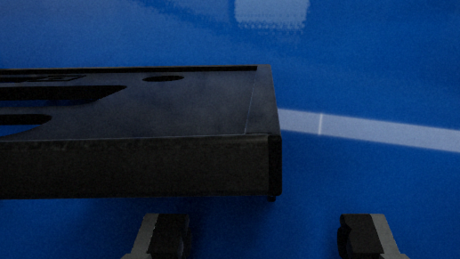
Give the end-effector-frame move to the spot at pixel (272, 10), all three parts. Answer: right: 0.011 meters, up: 0.007 meters, forward: 0.250 meters
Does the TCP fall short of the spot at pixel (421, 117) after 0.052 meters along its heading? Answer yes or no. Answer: yes
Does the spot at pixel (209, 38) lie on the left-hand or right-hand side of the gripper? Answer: left
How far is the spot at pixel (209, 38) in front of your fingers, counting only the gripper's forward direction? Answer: 0.194 meters
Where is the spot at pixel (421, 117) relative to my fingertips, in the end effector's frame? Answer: right: 0.097 meters, down: 0.012 meters, forward: 0.087 meters
